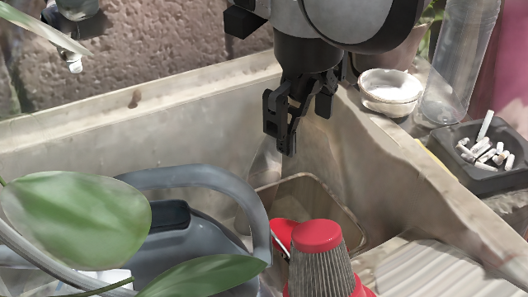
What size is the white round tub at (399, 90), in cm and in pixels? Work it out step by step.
Physical size ≈ 7.8 cm
Opposite edges: (358, 78), (416, 102)
Apparent size = √((416 − 358)² + (102 − 78)²) = 63 px
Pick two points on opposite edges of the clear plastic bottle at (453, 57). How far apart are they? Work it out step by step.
Physical size ≈ 5.4 cm
Opposite edges: (434, 52), (480, 64)
Apparent size = √((480 − 434)² + (64 − 52)²) = 48 px
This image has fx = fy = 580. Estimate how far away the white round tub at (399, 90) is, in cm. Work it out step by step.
Distance from the camera = focal length × physical size ÷ apparent size = 580 × 7.8 ÷ 63 = 71.8 cm
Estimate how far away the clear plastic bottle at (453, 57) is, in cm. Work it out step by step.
Distance from the camera = focal length × physical size ÷ apparent size = 580 × 5.4 ÷ 48 = 65.2 cm
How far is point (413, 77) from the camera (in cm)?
73.3
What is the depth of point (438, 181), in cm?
62.3
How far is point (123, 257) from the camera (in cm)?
35.2
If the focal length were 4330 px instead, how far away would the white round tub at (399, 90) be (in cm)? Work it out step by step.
Distance from the camera = focal length × physical size ÷ apparent size = 4330 × 7.8 ÷ 63 = 536.1 cm
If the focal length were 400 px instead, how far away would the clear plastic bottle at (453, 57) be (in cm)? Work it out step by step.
Distance from the camera = focal length × physical size ÷ apparent size = 400 × 5.4 ÷ 48 = 45.0 cm
